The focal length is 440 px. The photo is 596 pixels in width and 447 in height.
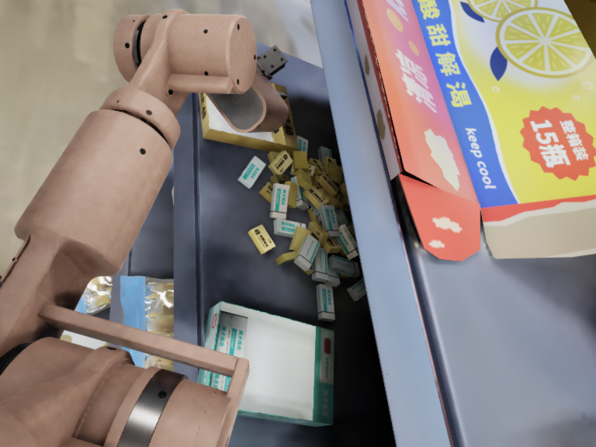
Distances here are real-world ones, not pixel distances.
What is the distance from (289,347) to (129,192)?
1.174ft

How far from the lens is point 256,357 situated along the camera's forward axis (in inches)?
21.29

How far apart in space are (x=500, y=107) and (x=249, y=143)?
39.6cm

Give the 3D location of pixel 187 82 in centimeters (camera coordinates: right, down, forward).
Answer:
(-8.5, -10.9, 33.9)

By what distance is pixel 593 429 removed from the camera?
0.959ft

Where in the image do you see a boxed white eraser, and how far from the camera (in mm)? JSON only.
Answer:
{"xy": [235, 339], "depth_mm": 524}

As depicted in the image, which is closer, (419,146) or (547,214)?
(419,146)

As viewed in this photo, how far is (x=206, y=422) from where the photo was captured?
0.695 feet

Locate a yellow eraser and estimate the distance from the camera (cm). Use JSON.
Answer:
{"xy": [278, 167], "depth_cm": 68.2}

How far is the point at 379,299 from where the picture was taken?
263mm

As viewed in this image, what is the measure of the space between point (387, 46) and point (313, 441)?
0.454m

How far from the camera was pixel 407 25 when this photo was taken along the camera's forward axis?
0.379m

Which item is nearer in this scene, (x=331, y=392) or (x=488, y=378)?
(x=488, y=378)

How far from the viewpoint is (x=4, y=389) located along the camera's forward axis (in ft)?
0.677

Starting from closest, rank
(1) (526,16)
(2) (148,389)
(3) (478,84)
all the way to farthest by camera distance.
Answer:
(2) (148,389), (3) (478,84), (1) (526,16)

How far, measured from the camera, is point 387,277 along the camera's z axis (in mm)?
266

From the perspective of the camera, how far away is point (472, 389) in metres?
0.246

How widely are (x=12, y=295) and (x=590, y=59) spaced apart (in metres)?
0.467

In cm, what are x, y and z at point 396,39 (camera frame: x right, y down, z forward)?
(7.7, -14.4, 34.5)
